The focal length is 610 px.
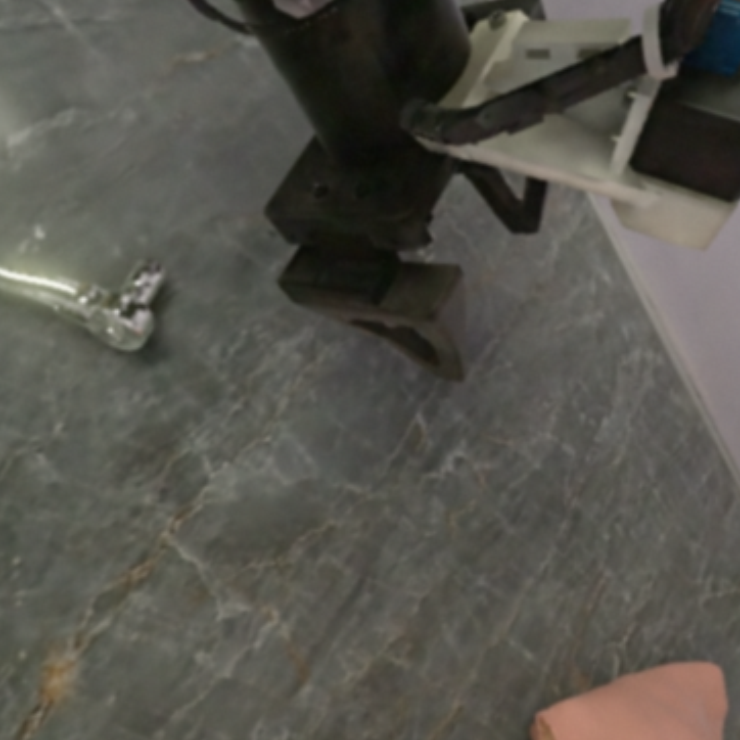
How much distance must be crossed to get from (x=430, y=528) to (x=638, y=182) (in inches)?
8.03

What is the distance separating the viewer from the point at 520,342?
1.226 ft

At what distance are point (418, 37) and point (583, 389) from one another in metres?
0.276

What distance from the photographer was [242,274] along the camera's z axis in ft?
0.957

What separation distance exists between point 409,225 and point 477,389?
18.7 cm

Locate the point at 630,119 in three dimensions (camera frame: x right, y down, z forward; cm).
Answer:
(6.5, -6.0, 15.4)

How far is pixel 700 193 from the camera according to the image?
0.535 feet

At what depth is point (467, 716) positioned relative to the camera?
0.303 metres

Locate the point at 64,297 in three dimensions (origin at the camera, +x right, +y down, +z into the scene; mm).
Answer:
(-113, -25, 235)

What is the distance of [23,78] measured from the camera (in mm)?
263

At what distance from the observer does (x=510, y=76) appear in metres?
0.177

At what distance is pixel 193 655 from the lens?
24.5 centimetres

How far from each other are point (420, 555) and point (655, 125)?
226 mm

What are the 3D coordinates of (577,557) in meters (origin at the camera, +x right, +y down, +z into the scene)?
(0.131, 0.119, 0.364)

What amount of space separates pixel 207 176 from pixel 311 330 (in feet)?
0.277

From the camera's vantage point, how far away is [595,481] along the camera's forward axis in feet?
1.262

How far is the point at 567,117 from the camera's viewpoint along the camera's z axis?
0.584 ft

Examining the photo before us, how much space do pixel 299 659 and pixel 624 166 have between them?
23.5cm
